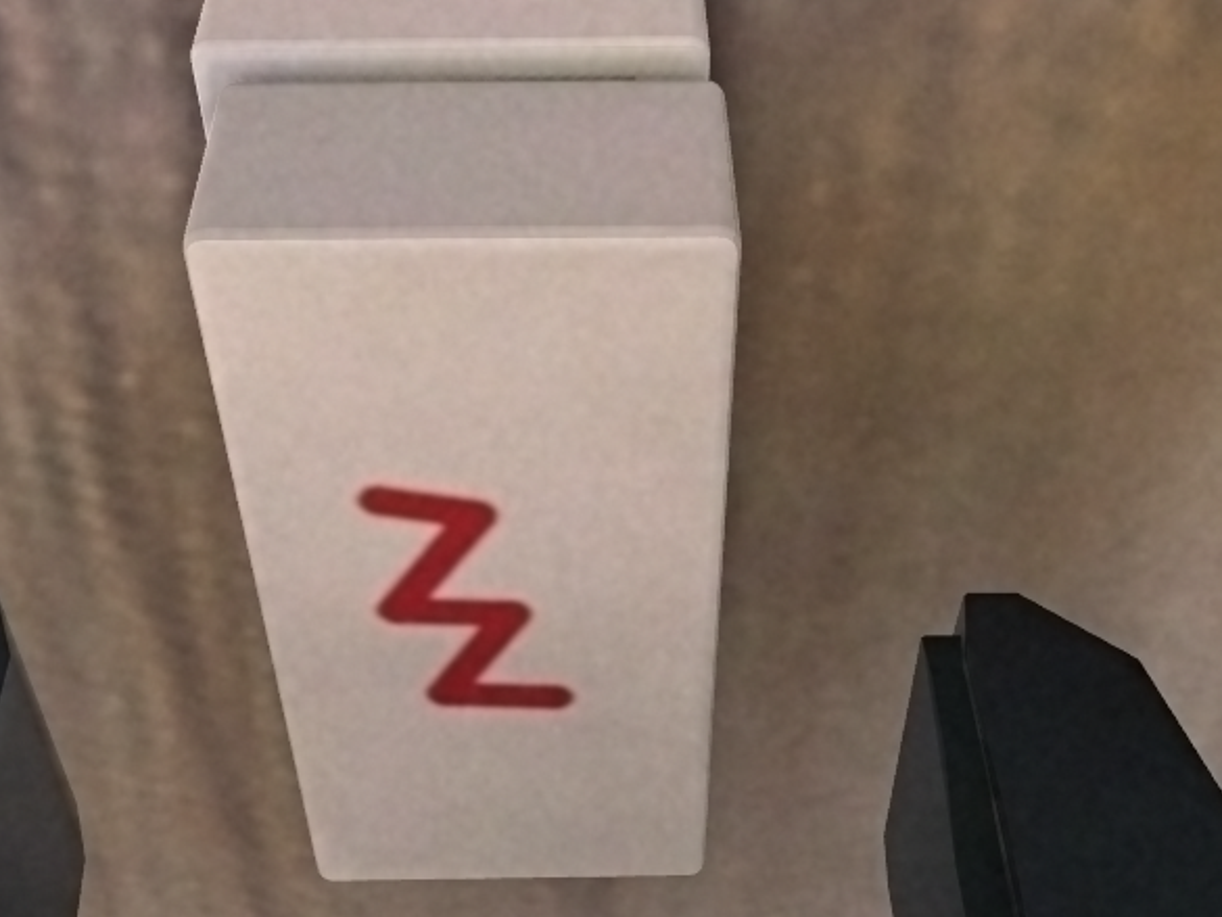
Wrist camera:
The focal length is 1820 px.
### Any idea how wide the block at <502, 521> is (inches)?
1.1 inches

### In this picture, how far from the camera is the block at <502, 521> (inches)?
4.3 inches

